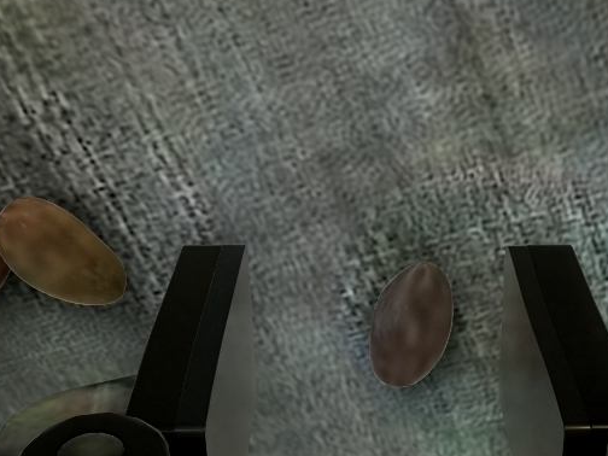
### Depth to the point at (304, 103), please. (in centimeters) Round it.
13 cm

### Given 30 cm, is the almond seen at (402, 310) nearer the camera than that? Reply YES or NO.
YES

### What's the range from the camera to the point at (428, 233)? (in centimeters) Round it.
14 cm

